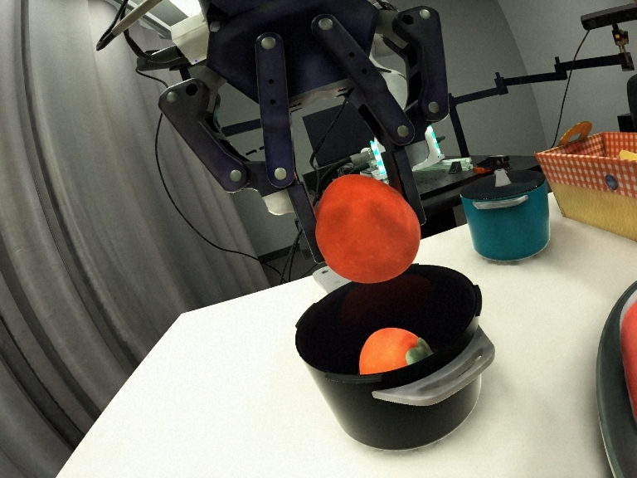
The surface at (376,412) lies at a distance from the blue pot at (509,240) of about 25.5 cm.
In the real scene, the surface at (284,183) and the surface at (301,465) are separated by 18.0 cm, point to point.
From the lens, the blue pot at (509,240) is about 29.0 cm away.
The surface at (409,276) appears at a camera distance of 22.0 cm.
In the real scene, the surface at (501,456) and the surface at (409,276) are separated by 14.3 cm, point to point.
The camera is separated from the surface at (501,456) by 11.9 cm.
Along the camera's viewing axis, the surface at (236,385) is 27.5 cm out.
